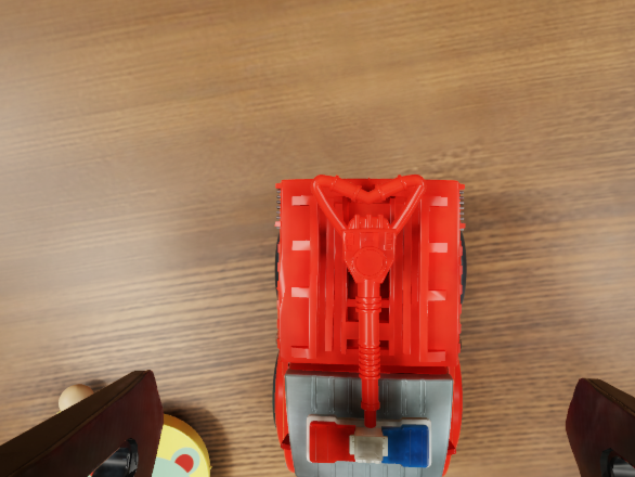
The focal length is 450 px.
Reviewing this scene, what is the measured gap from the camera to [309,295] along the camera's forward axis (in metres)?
0.108

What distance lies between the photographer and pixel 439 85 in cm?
17.1

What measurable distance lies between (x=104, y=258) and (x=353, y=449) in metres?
0.131

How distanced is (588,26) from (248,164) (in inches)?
5.43

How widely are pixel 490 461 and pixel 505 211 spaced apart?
0.096 metres

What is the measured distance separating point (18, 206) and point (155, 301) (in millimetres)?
67

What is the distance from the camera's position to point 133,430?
0.087 meters

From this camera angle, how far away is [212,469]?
18.2 cm

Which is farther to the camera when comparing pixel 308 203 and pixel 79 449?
pixel 308 203

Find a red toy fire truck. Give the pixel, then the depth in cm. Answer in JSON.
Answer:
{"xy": [346, 389], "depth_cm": 10.8}

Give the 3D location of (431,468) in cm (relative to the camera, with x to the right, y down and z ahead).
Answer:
(2.8, 5.6, 10.8)

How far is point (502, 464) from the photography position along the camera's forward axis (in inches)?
6.64

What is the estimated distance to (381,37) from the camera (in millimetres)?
173

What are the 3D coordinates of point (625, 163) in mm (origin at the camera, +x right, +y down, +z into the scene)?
(115, -28, 163)

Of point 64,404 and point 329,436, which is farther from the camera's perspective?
point 64,404

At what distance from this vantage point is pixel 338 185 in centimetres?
9.9

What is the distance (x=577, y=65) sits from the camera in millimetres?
165
